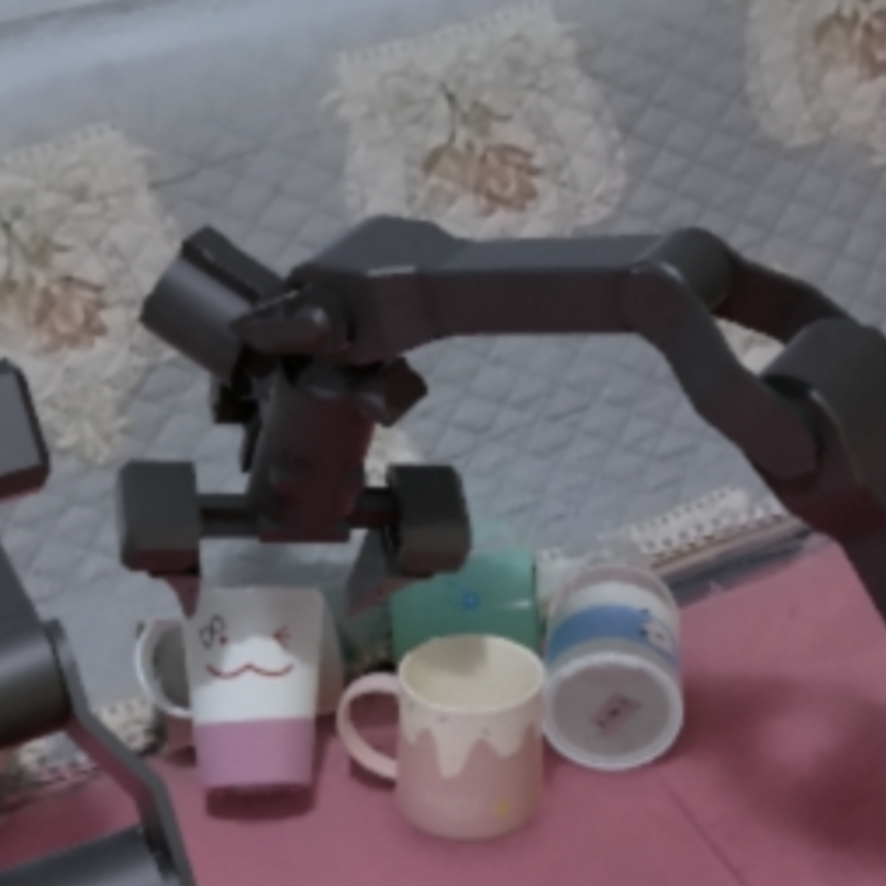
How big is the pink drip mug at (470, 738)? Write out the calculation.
Real size ≈ 11.9 cm
Edge pixels: (339, 735), (542, 740)
Size in pixels = √((542 - 339)² + (740 - 735)²) = 203 px
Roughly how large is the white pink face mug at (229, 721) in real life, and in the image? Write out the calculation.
Real size ≈ 11.3 cm
Edge pixels: (229, 588), (229, 794)
Size in pixels = 794 - 588 = 206 px
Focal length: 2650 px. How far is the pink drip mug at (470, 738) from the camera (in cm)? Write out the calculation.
Distance = focal length × real size / size in pixels = 2650 × 11.9 / 203 = 155.3 cm
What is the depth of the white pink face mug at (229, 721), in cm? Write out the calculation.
Distance = focal length × real size / size in pixels = 2650 × 11.3 / 206 = 145.4 cm
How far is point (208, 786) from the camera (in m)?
1.48
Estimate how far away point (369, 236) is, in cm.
130.9
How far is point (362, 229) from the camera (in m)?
1.32
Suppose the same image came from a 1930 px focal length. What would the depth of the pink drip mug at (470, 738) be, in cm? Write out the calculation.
Distance = focal length × real size / size in pixels = 1930 × 11.9 / 203 = 113.1 cm
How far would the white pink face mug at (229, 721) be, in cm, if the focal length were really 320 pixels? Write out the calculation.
Distance = focal length × real size / size in pixels = 320 × 11.3 / 206 = 17.6 cm
